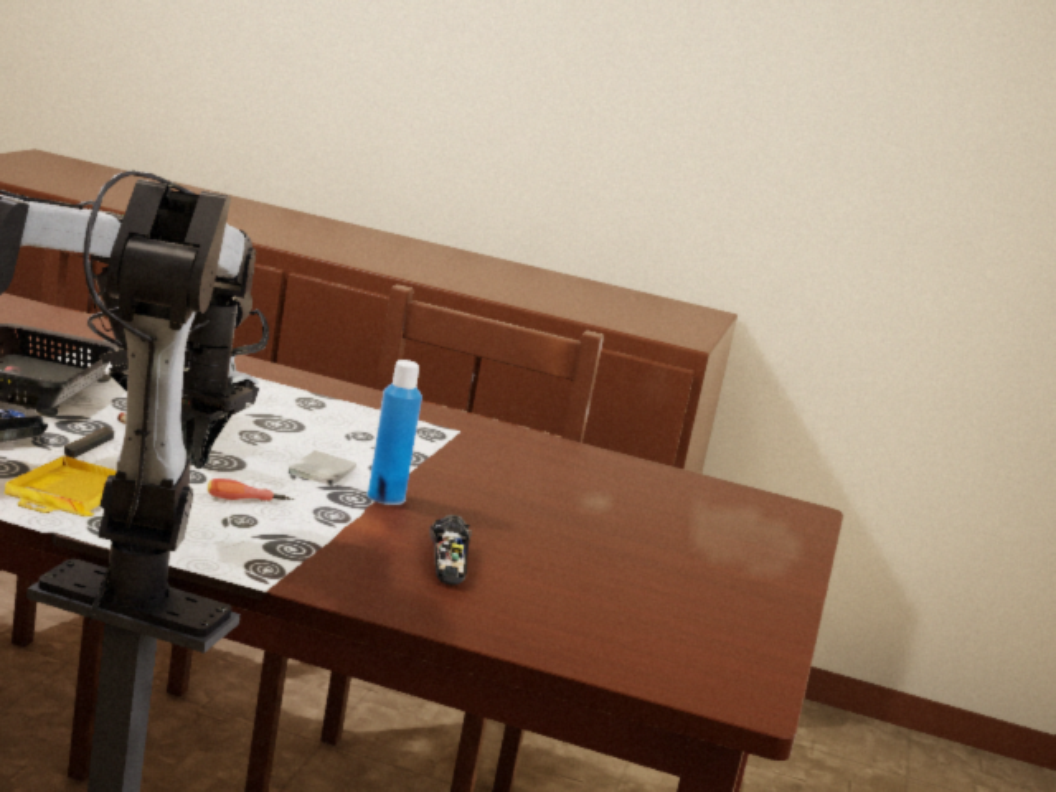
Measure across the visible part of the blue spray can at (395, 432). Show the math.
Real span ≈ 16.3 cm
Opposite edges: (384, 504), (403, 387)
Span in pixels = √((403 - 384)² + (504 - 387)²) = 119 px
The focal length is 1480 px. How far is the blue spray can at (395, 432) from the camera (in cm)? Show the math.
Depth = focal length × real span / span in pixels = 1480 × 16.3 / 119 = 202.7 cm
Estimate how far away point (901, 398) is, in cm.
327.2
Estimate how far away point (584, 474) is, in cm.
224.4
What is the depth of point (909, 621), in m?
3.39
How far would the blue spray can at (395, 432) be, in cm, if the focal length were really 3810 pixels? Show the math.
Depth = focal length × real span / span in pixels = 3810 × 16.3 / 119 = 521.9 cm
